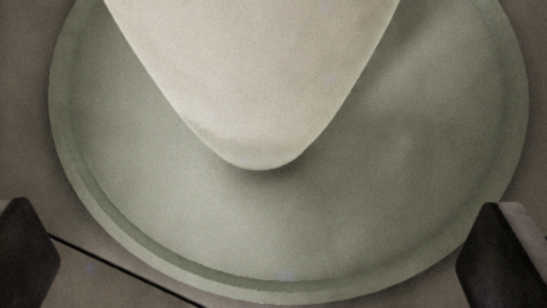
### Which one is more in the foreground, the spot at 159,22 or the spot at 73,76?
The spot at 159,22 is the nearer one.

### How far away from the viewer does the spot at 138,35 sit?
It's 75 mm away.

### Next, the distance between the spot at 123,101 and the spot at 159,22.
Around 112 mm.

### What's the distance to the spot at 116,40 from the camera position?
I'd say 180 mm.

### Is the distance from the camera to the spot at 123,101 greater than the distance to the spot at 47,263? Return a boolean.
True

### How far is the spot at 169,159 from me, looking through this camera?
Maybe 157 mm.

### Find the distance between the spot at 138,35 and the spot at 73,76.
That's roughly 117 mm.

